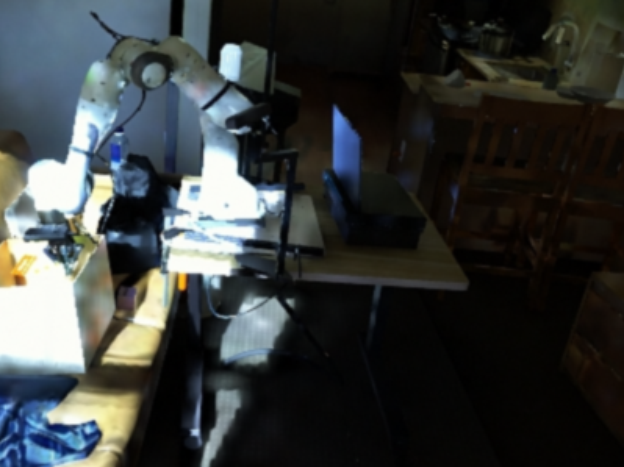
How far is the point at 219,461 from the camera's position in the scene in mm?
2294

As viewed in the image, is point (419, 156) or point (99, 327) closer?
point (99, 327)

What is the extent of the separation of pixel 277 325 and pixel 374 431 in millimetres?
705

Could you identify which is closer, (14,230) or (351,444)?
(14,230)

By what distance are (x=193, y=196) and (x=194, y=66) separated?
1.791 feet

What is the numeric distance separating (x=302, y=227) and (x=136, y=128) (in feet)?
6.232

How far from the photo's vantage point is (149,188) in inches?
93.99

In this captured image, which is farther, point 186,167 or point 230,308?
point 186,167

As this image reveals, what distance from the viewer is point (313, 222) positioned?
2.277 metres

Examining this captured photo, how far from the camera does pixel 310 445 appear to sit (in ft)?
7.944

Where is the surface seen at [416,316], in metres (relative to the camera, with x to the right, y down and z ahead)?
(0.478, 0.381, 3.265)

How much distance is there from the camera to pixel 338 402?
2.648 m

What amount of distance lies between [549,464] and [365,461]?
0.652m

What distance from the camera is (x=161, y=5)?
3.490 m

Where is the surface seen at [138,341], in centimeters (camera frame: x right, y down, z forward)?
(-52.2, 32.5, 204.1)

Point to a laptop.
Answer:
[391,200]

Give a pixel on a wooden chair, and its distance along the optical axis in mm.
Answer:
(502, 172), 3167 mm

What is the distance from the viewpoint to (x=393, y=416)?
2437 mm

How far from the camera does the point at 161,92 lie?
12.119 feet
